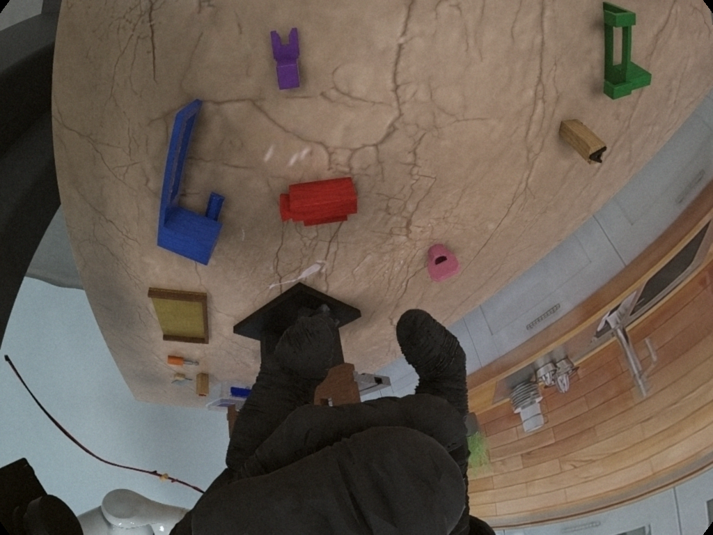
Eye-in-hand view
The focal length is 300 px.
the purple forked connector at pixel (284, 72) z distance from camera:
16.3 cm
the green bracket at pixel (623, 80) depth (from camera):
16.9 cm
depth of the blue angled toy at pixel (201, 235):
24.9 cm
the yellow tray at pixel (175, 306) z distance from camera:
37.8 cm
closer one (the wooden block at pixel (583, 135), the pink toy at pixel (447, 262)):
the wooden block
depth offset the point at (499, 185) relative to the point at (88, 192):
10.5 cm
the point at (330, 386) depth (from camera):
30.5 cm
